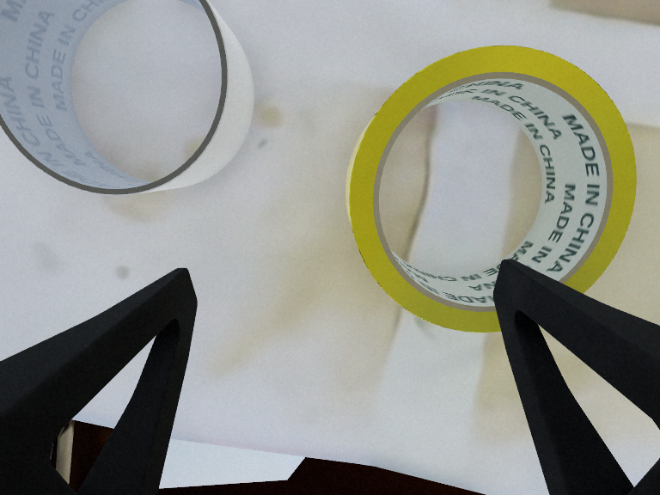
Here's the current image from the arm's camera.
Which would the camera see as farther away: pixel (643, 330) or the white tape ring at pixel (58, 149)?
The white tape ring at pixel (58, 149), it's more distant.
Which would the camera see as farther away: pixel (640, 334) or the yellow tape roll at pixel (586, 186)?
The yellow tape roll at pixel (586, 186), it's more distant.
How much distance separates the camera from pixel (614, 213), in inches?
Around 5.5 in.
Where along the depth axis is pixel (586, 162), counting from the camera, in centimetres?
14.7 cm.
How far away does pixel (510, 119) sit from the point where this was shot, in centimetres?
It's about 17.8 cm away.
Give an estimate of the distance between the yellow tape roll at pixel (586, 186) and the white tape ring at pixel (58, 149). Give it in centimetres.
My estimate is 19.5 cm.
